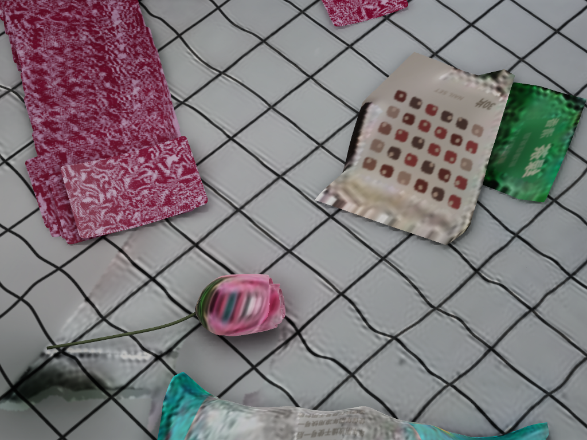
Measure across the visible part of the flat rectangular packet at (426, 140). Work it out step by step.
Real size ≈ 9.6 cm
Opposite edges: (357, 117), (488, 161)
Apparent size = √((488 - 357)² + (161 - 117)²) = 138 px
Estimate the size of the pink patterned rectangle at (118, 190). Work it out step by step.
Real size ≈ 8.8 cm
Opposite edges: (70, 203), (198, 171)
Apparent size = √((198 - 70)² + (203 - 171)²) = 132 px
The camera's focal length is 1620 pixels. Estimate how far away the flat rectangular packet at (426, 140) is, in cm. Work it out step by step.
Distance from the camera = focal length · real size / apparent size = 1620 · 9.6 / 138 = 112.7 cm
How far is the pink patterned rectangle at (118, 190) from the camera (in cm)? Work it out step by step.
Distance from the camera = focal length · real size / apparent size = 1620 · 8.8 / 132 = 108.0 cm
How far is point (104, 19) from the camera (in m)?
1.174
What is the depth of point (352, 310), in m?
1.030
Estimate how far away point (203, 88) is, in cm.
114.0
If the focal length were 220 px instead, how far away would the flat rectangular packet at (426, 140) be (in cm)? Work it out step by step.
Distance from the camera = focal length · real size / apparent size = 220 · 9.6 / 138 = 15.3 cm
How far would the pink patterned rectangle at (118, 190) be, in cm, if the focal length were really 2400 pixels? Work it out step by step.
Distance from the camera = focal length · real size / apparent size = 2400 · 8.8 / 132 = 160.0 cm
